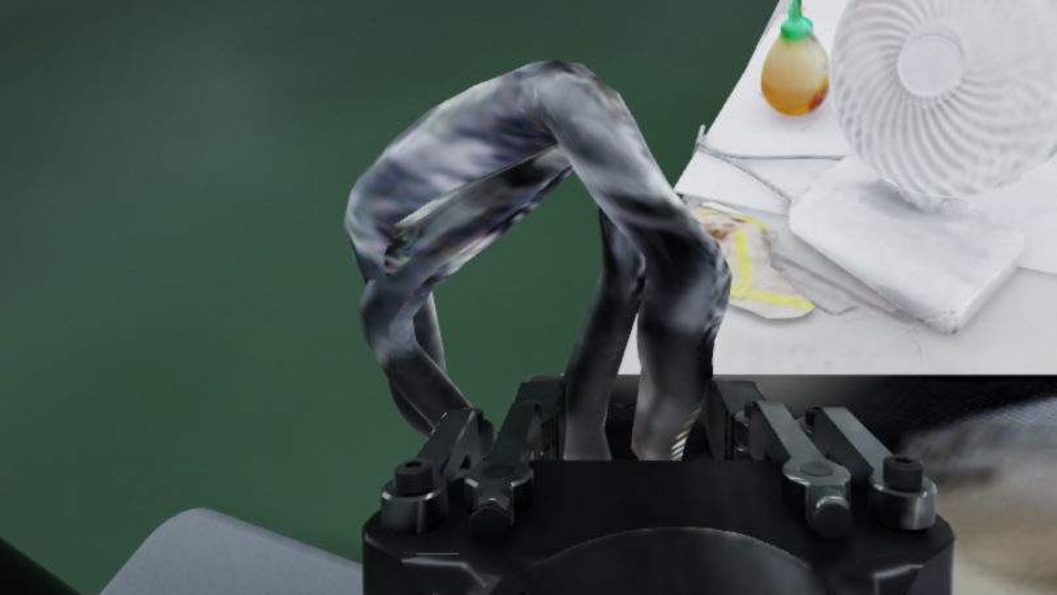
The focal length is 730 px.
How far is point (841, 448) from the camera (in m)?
0.136
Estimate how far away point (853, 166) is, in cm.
54.1
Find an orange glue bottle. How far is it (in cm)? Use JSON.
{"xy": [798, 68], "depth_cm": 61.3}
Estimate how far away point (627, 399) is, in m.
0.276
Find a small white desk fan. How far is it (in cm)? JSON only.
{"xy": [978, 68], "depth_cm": 40.5}
